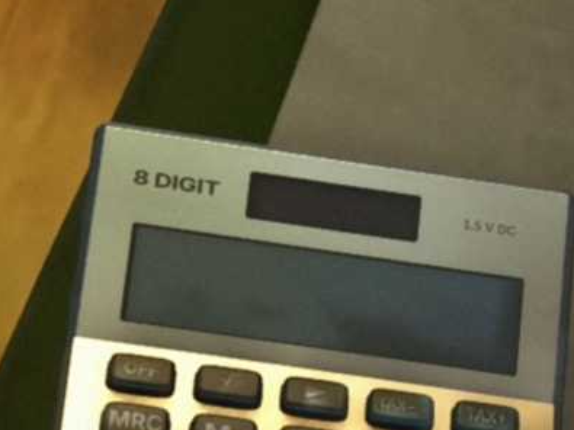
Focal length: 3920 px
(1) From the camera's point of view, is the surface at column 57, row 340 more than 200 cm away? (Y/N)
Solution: N.
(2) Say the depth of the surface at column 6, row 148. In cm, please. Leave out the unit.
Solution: 187.6
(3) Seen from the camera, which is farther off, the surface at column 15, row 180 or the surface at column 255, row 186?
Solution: surface at column 15, row 180
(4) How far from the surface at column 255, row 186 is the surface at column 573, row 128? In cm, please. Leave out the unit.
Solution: 9.5
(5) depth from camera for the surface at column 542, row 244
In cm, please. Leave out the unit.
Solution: 81.4
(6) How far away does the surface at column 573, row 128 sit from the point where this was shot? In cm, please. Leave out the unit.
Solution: 87.4
